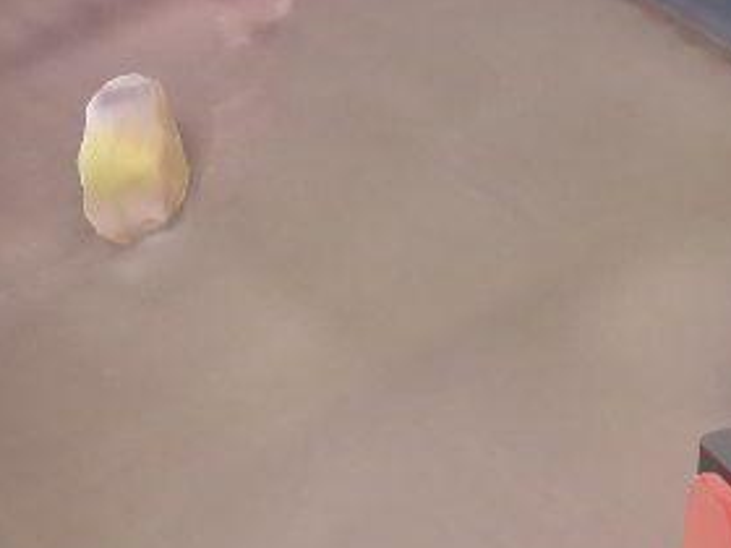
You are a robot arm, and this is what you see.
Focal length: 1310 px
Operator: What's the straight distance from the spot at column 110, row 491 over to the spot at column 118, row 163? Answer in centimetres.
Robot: 25.1cm
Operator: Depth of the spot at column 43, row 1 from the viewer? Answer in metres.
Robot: 1.158m
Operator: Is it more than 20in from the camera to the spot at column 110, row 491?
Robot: yes
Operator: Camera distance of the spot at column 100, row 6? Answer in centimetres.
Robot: 115.4cm
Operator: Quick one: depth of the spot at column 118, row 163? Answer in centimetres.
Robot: 92.9cm
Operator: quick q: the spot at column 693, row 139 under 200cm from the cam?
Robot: yes
